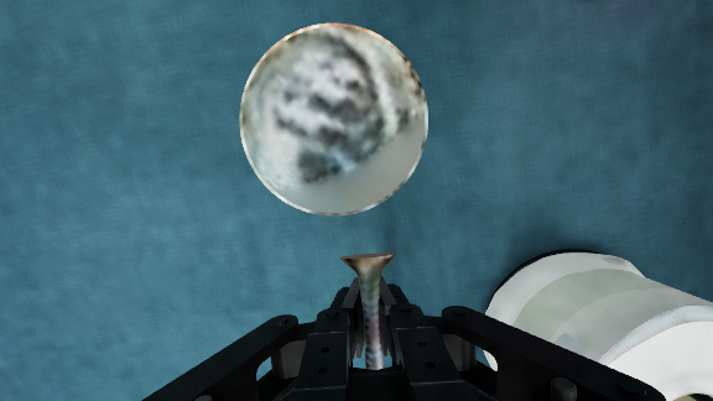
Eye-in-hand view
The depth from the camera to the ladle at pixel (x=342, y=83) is 5.6 inches.
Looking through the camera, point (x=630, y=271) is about 8.6 inches away.
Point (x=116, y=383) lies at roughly 10.3 inches from the camera.
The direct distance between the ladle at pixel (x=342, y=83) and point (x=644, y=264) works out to 11.0 inches.
